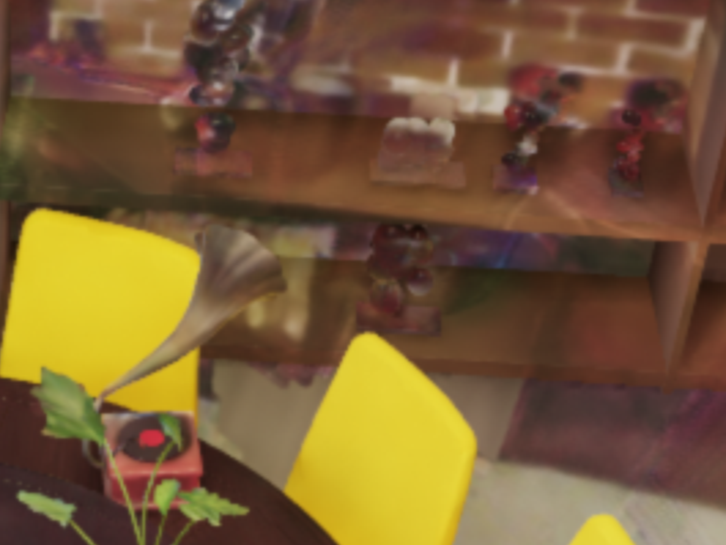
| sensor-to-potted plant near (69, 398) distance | 3.20 metres |
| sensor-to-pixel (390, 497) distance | 3.79 metres |
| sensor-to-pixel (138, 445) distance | 3.58 metres |
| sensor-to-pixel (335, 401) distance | 3.87 metres |
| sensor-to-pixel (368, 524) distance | 3.84 metres |
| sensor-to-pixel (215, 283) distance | 3.39 metres |
